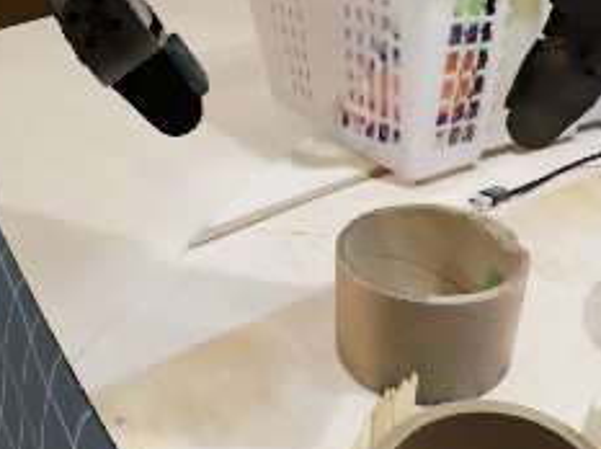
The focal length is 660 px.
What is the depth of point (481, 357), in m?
0.276
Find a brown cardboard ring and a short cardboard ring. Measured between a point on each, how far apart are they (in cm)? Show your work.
Brown cardboard ring: pixel (481, 434), depth ≈ 24.9 cm
Short cardboard ring: pixel (426, 318), depth ≈ 26.0 cm
Gap in the image plane ≈ 4.9 cm
Depth gap = 26.0 - 24.9 = 1.1 cm
Distance = sqrt(gap in the image plane^2 + depth gap^2) = sqrt(4.9^2 + 1.1^2) = 5.0 cm
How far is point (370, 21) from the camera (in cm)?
42.7
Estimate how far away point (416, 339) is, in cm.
26.7
